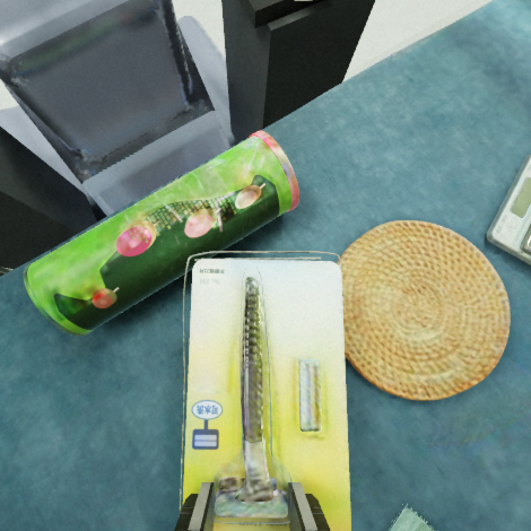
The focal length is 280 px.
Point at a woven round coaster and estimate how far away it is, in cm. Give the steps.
Position in the image: (426, 312)
Opposite edges: (422, 221), (430, 400)
Span in pixels = sqrt((430 - 422)**2 + (400 - 221)**2) = 179 px
Physical span ~ 15.8 cm
Depth = focal length * physical span / span in pixels = 280 * 15.8 / 179 = 24.7 cm
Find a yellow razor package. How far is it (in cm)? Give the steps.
Position in the image: (293, 419)
Opposite edges: (182, 427), (347, 427)
Span in pixels = 347 - 182 = 165 px
Physical span ~ 9.6 cm
Depth = focal length * physical span / span in pixels = 280 * 9.6 / 165 = 16.3 cm
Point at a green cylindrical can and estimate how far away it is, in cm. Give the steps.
Position in the image: (127, 252)
Opposite edges: (39, 310), (290, 163)
Span in pixels = sqrt((290 - 39)**2 + (310 - 163)**2) = 291 px
Physical span ~ 20.4 cm
Depth = focal length * physical span / span in pixels = 280 * 20.4 / 291 = 19.6 cm
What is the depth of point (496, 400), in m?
0.244
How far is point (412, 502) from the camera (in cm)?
23.1
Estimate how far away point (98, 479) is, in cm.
23.3
